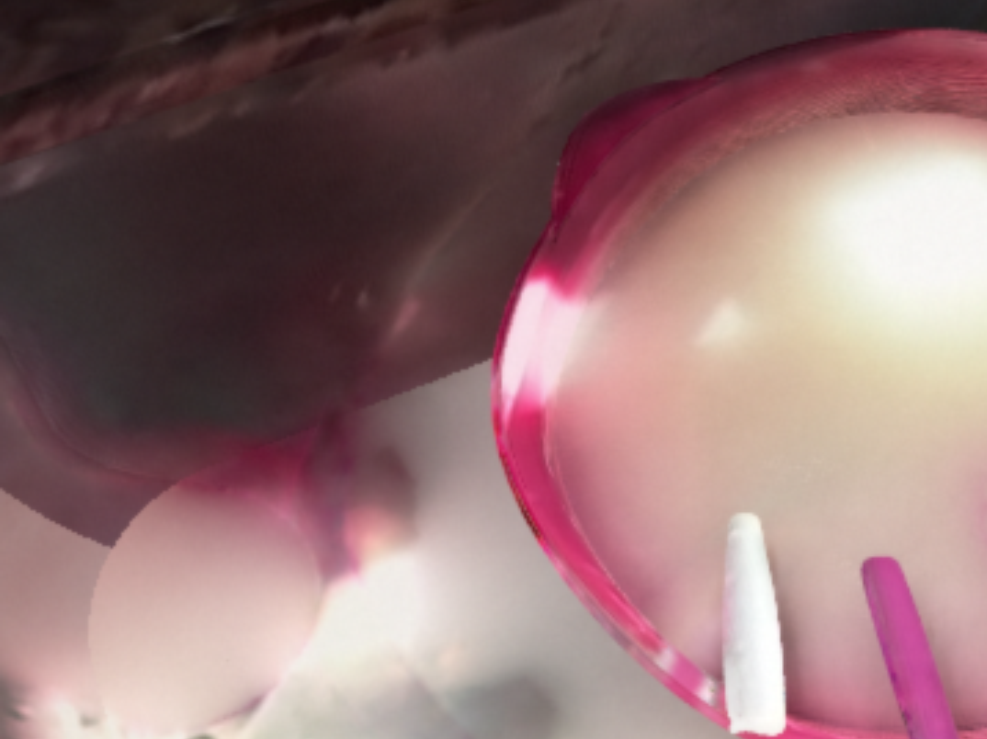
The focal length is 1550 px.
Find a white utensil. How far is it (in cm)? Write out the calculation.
Position in the image: (743, 654)
Opposite edges: (722, 626), (776, 623)
Size in the image = √((776 − 722)² + (626 − 623)²) = 54 px
Actual size ≈ 1.2 cm
Depth = focal length × actual size / size in the image = 1550 × 1.2 / 54 = 34.4 cm
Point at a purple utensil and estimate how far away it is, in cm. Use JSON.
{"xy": [916, 704], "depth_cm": 32.5}
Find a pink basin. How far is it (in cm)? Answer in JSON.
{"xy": [941, 274], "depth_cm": 39.1}
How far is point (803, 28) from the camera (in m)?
0.416
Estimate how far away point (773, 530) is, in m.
0.359
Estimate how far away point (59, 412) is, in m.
0.406
